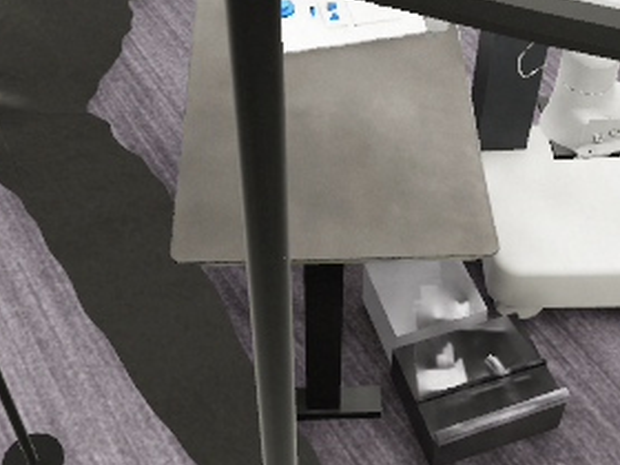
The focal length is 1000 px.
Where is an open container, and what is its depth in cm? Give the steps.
Pixel: (512, 393)
Edges: (405, 411), (546, 364)
Size in the image = sqrt((546 - 405)**2 + (411 - 364)**2) = 149 px
Actual size ~ 35.4 cm
Distance = focal length * actual size / size in the image = 1000 * 35.4 / 149 = 237.6 cm
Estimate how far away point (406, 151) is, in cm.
199.4
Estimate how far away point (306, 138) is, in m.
2.013
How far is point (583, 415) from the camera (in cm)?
241.8
